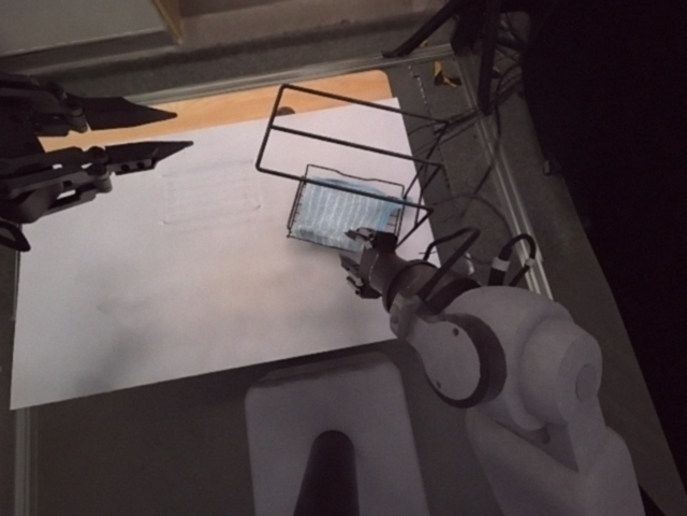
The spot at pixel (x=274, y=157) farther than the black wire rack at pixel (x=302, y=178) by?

29.6 centimeters

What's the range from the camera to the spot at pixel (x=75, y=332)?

51.9 centimeters

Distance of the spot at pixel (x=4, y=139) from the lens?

16.8 centimeters

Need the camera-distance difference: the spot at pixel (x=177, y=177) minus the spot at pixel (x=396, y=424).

-23.3 centimeters

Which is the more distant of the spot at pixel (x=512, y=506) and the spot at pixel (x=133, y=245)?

the spot at pixel (x=133, y=245)

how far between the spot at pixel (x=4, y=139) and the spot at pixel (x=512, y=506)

45.9 centimeters

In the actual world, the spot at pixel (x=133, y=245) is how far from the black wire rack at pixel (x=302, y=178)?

45.3 centimeters

